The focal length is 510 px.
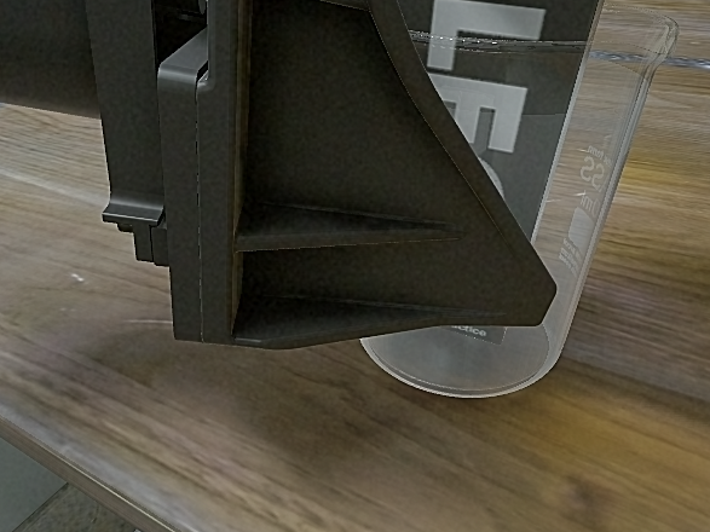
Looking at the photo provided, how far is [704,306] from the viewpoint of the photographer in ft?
0.592

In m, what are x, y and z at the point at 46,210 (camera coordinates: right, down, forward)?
(-0.160, -0.026, 0.278)

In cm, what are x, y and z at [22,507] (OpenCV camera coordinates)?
(-70.2, 51.3, 103.5)

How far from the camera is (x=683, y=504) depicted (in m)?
0.119

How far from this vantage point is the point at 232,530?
12.3 cm

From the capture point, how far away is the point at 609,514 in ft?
0.389

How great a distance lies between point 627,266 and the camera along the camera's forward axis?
204 mm

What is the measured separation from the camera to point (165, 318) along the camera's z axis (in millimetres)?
197

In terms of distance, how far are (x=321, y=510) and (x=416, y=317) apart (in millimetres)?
58

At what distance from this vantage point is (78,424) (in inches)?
6.16

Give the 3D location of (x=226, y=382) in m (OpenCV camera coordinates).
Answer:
(-0.043, 0.040, 0.167)

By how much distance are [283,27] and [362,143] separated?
0.073 ft

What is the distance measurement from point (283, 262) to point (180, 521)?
76 millimetres

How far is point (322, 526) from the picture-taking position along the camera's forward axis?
0.122 m

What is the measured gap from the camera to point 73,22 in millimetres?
102

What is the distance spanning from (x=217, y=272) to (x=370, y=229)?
30 millimetres

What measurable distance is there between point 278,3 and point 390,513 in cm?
11.2
